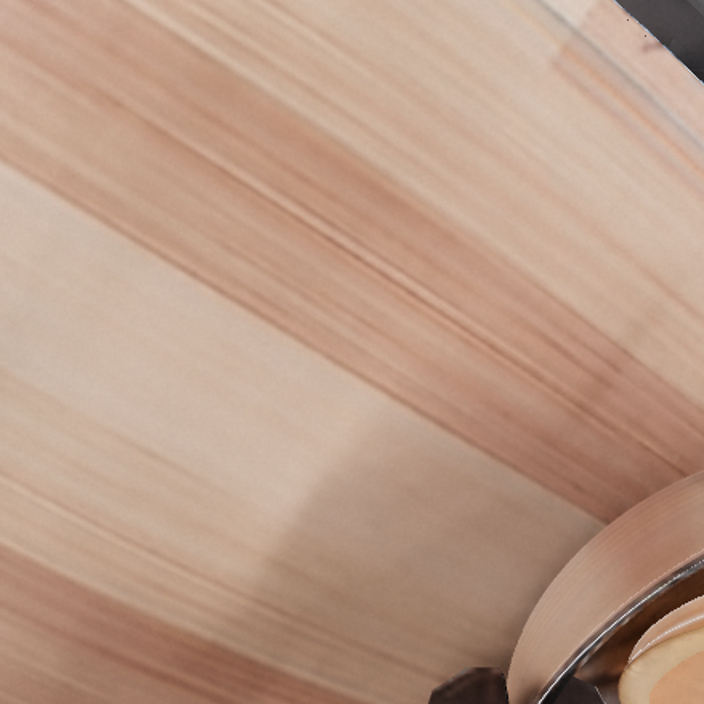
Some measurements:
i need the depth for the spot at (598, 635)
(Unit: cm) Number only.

9.3

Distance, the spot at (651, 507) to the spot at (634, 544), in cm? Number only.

0.7

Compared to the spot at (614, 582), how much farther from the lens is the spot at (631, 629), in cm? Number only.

2.2

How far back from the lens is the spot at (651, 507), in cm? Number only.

11.3

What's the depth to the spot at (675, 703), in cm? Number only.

10.3

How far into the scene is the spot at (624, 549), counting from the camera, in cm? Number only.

10.9

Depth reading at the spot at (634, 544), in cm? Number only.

10.9

